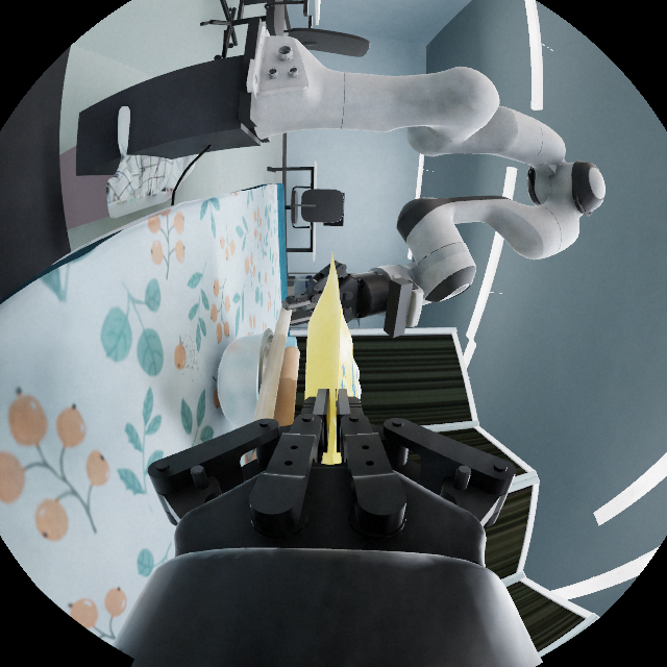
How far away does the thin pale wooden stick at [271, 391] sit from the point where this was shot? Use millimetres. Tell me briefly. Approximately 239 mm.
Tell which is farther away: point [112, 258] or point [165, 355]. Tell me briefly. Point [165, 355] is farther.
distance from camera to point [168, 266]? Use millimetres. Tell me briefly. Roughly 178 mm.
